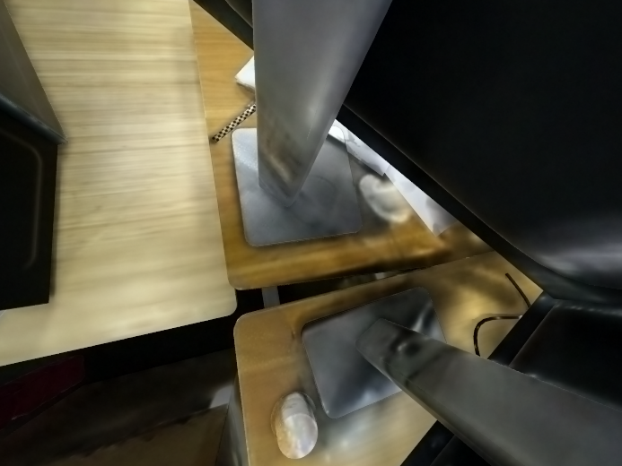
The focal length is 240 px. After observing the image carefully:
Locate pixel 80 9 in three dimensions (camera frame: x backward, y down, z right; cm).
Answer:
(-46.9, -44.1, -45.3)

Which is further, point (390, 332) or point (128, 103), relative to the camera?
point (128, 103)

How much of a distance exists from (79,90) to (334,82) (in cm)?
57.2

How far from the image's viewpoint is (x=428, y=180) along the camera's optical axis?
27.4cm

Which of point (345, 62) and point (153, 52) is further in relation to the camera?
point (153, 52)

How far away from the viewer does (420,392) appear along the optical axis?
0.22m

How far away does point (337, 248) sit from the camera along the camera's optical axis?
1.366 ft

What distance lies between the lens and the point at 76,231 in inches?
16.10

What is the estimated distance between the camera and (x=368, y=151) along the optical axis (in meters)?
0.45

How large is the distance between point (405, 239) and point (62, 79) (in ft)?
2.31

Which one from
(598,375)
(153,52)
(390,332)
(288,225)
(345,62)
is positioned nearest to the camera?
(345,62)

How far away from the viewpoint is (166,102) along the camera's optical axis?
0.47 m

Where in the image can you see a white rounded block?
(293, 407)

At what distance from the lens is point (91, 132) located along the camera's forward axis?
0.44 metres

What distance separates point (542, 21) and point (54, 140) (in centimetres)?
62.0

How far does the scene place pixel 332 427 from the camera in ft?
1.19

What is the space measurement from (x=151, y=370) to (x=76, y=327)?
71.5 cm

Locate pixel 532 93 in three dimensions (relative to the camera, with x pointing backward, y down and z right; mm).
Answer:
(-137, -81, 129)
